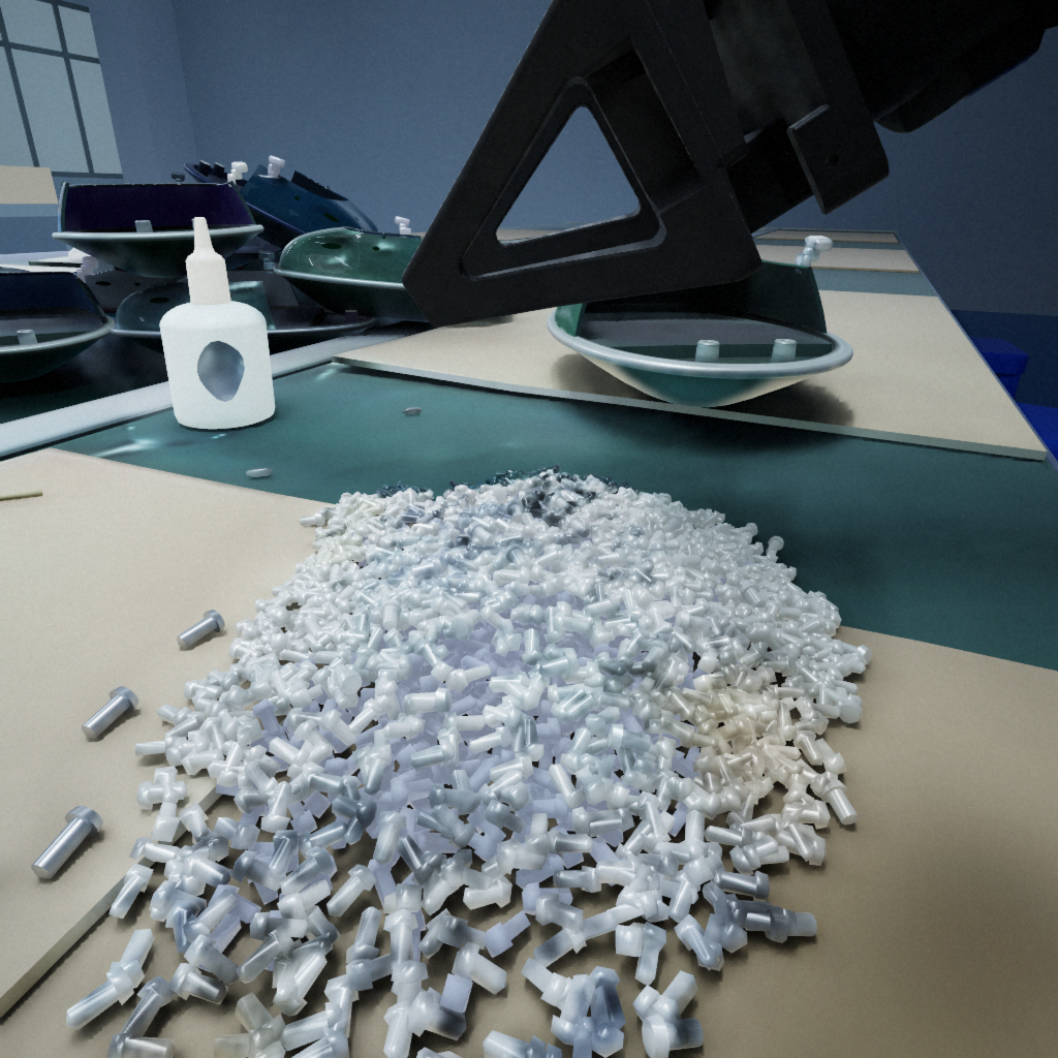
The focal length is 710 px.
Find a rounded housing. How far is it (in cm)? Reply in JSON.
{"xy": [94, 217], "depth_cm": 58.9}
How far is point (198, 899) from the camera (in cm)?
10.5
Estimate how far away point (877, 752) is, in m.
0.139
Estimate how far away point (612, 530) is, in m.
0.191
